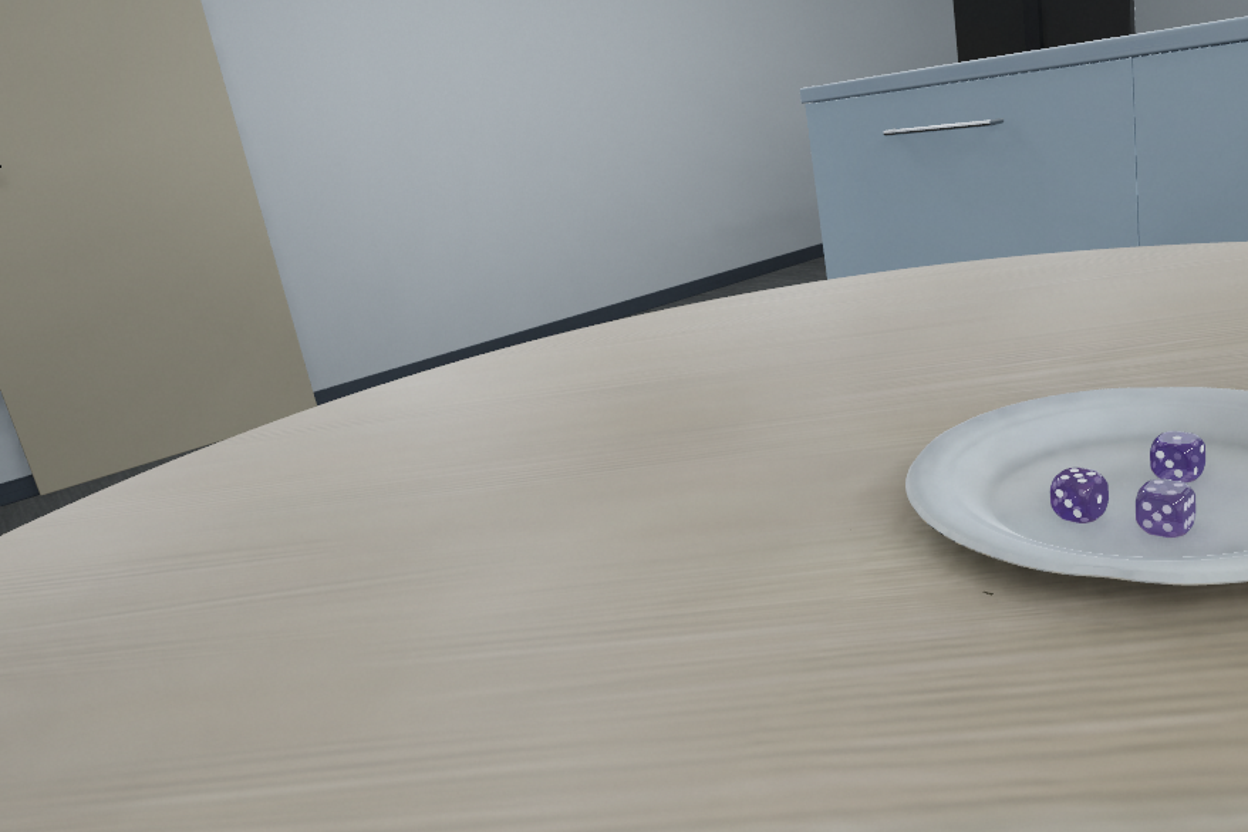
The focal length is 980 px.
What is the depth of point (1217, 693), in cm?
23.0
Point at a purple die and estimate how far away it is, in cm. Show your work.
Location: (1082, 487)
Opposite edges: (1050, 495), (1108, 495)
Size in pixels = 1108 - 1050 = 58 px
Physical size ≈ 1.8 cm
Distance = focal length × physical size / size in pixels = 980 × 1.8 / 58 = 30.4 cm
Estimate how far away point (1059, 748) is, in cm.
22.0
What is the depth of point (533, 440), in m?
0.499
